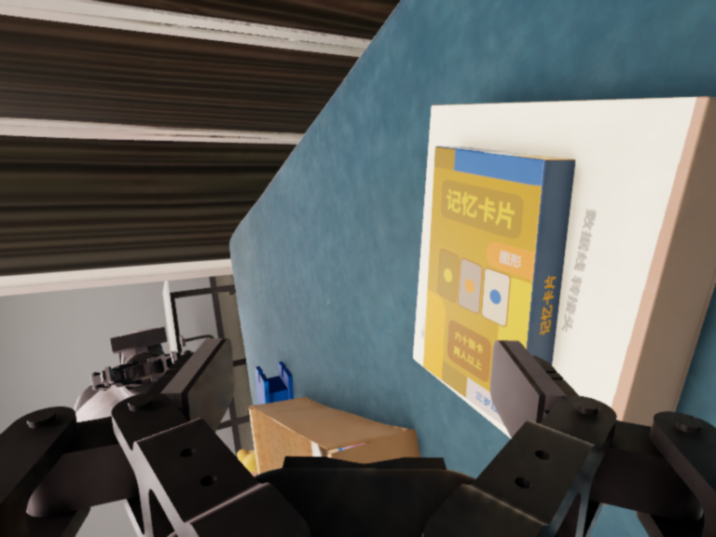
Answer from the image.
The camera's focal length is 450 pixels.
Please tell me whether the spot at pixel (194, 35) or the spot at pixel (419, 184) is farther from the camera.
spot at pixel (194, 35)
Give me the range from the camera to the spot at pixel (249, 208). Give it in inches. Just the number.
58.2
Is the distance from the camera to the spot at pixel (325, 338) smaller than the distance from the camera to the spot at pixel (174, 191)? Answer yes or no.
yes
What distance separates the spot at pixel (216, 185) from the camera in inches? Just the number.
55.0
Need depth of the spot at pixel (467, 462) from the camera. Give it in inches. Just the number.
15.8
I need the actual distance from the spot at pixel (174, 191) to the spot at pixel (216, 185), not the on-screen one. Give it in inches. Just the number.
4.9
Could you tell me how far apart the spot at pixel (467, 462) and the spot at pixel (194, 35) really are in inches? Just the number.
33.7
